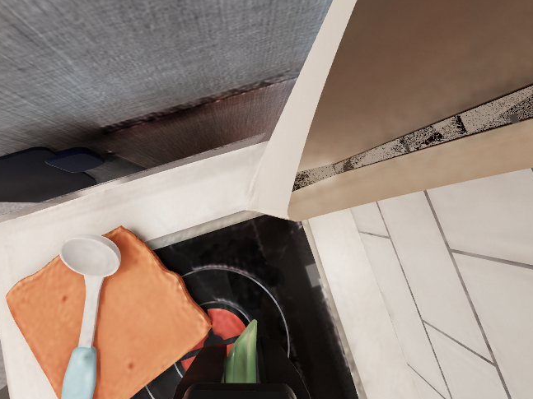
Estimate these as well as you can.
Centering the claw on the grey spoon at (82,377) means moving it 4.0 inches left and 1.1 inches down.
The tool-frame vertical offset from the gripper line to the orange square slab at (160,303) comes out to 0.6 inches up.
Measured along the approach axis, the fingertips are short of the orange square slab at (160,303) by 1.4 inches.
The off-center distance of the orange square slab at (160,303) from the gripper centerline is 2.2 inches left.
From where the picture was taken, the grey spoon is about 5.5 inches away.
